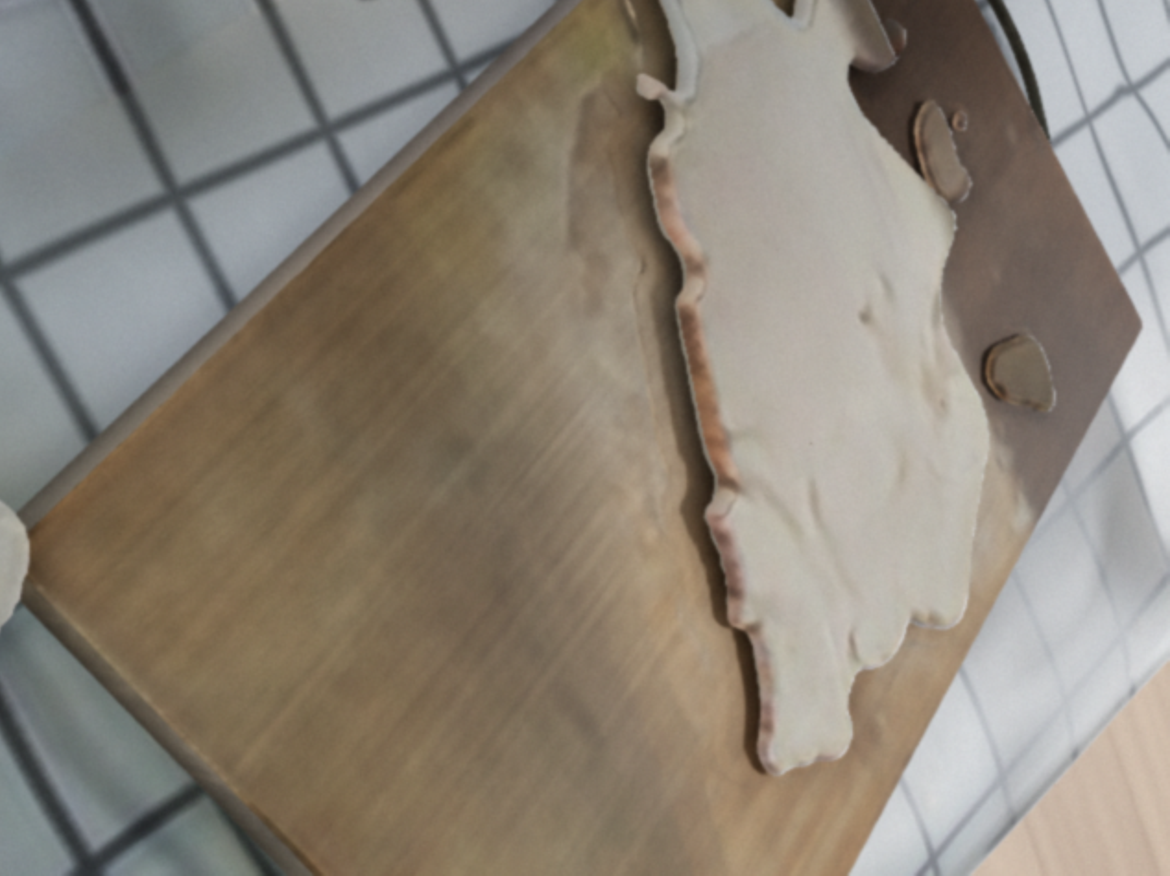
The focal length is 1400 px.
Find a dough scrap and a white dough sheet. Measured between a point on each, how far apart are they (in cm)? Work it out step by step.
Dough scrap: pixel (1010, 371), depth ~ 38.5 cm
White dough sheet: pixel (892, 419), depth ~ 34.9 cm
Offset across the image ~ 4.6 cm
Depth offset = 38.5 - 34.9 = 3.6 cm
Total distance = sqrt(offset across the image**2 + depth offset**2) = sqrt(4.6**2 + 3.6**2) = 5.8 cm
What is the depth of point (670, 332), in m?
0.315
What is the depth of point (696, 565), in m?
0.313
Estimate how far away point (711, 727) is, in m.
0.312
